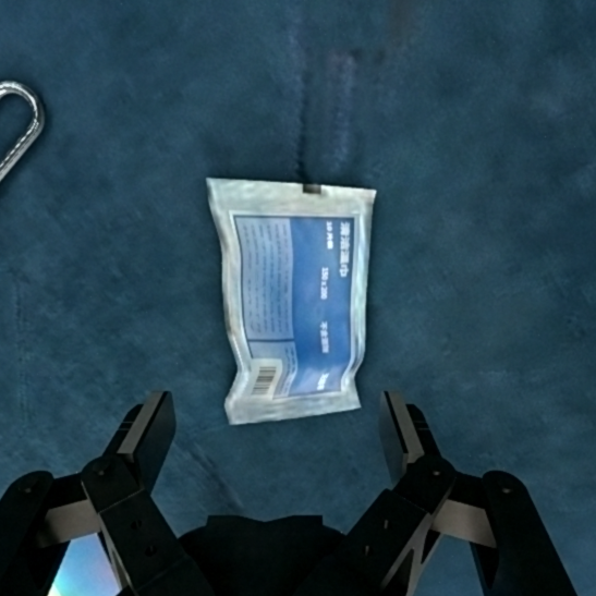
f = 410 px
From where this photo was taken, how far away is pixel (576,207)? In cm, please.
22.2 centimeters or so.

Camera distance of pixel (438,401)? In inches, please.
Roughly 9.7 inches from the viewpoint.

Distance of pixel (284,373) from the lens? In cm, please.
Close to 22.8 centimeters.

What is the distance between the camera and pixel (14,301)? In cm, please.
23.2 centimeters or so.

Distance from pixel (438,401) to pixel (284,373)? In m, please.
About 0.097 meters.

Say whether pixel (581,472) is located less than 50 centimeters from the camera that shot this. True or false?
true

